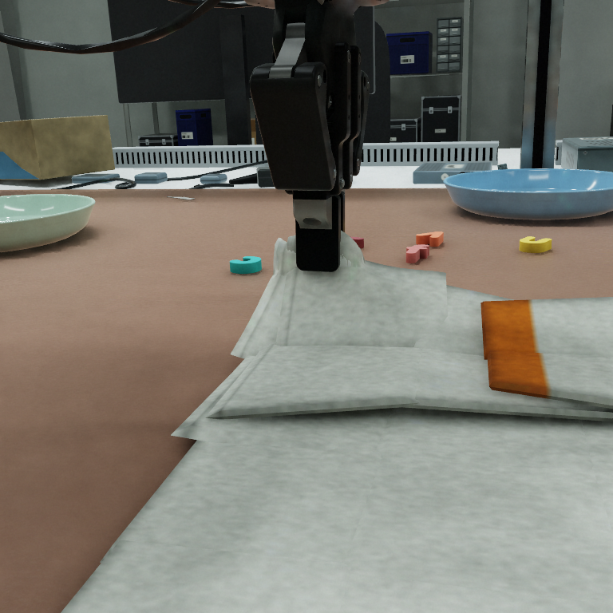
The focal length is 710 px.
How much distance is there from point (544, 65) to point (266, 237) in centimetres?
42.6

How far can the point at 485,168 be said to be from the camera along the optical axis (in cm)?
107.9

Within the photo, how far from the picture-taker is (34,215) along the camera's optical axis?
79.9 cm

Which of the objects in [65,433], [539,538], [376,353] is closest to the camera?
[539,538]

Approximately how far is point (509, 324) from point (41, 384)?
0.227 meters

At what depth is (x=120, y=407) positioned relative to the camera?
1.047 feet

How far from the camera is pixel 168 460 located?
0.887 feet

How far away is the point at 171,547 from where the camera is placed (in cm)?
20.8

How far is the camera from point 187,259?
601 mm

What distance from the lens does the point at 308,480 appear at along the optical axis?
24.2 centimetres

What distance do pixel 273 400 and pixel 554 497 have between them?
4.46 inches

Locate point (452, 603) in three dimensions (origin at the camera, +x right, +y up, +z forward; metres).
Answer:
(0.037, -0.076, 0.181)

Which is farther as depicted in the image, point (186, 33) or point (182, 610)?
point (186, 33)

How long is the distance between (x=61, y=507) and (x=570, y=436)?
186 millimetres

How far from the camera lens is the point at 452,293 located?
0.351 metres

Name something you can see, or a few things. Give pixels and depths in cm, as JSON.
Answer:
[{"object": "blue plate", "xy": [594, 196], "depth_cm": 67.6}, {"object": "green plate", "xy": [17, 224], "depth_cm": 63.3}, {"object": "carton", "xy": [25, 158], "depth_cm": 121.5}]

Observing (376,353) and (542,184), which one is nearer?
(376,353)

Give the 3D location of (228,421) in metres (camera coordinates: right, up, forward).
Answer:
(-0.031, -0.046, 0.283)
